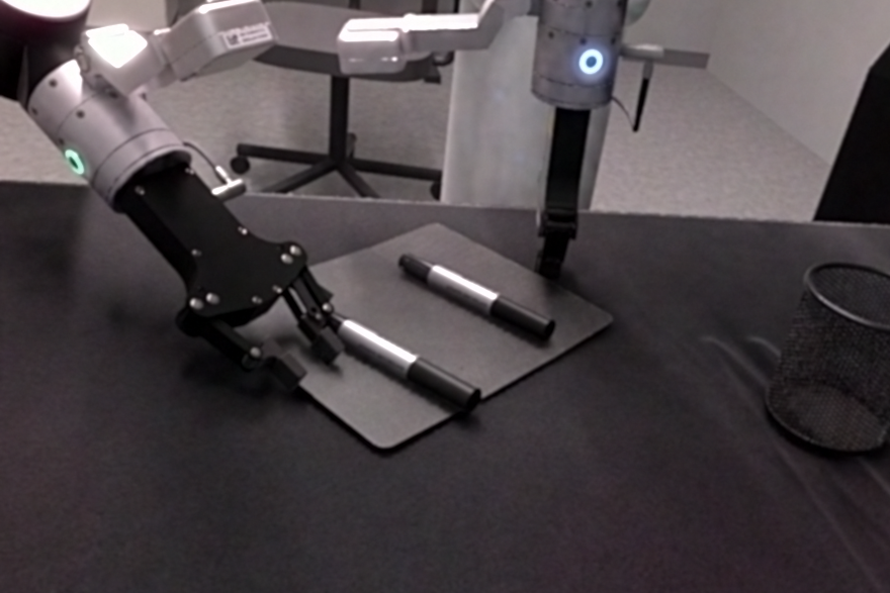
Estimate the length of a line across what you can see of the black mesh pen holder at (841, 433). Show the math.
Physical span ≈ 12.7 cm
Opposite edges: (826, 452), (887, 270)
Span in pixels = √((887 - 826)² + (452 - 270)²) = 192 px
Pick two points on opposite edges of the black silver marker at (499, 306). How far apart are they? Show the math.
Physical span ≈ 10.5 cm
Opposite edges: (429, 273), (554, 333)
Span in pixels = √((554 - 429)² + (333 - 273)²) = 139 px
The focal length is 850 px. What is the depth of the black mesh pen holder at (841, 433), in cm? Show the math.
Depth = focal length · physical span / span in pixels = 850 · 12.7 / 192 = 56.2 cm
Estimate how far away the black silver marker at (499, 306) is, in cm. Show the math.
Depth = focal length · physical span / span in pixels = 850 · 10.5 / 139 = 64.2 cm
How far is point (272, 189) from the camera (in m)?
2.25
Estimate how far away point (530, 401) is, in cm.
55.1
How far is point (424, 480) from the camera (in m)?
0.47
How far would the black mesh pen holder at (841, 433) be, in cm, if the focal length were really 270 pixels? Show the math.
Depth = focal length · physical span / span in pixels = 270 · 12.7 / 192 = 17.9 cm
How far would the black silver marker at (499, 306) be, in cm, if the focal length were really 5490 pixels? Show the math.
Depth = focal length · physical span / span in pixels = 5490 · 10.5 / 139 = 414.7 cm
